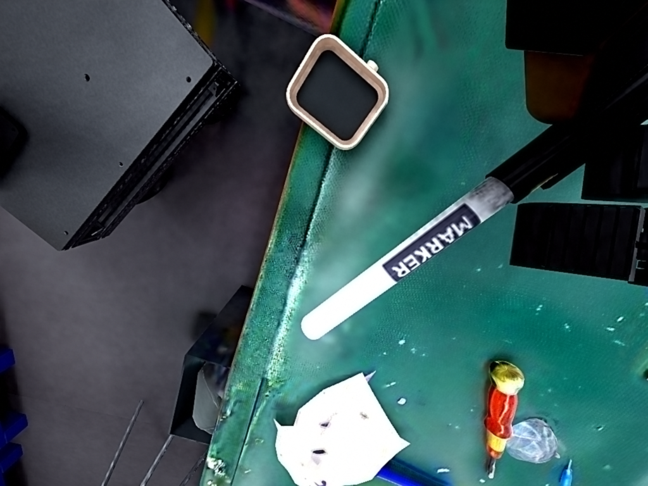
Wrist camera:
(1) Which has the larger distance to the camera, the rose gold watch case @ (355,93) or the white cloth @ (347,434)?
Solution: the white cloth
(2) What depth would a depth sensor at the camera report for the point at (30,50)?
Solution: 0.447 metres
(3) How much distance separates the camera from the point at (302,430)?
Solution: 0.181 metres
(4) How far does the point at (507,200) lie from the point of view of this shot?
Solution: 0.085 metres
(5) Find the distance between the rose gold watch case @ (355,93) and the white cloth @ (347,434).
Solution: 0.237 metres
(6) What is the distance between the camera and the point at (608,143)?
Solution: 0.076 metres
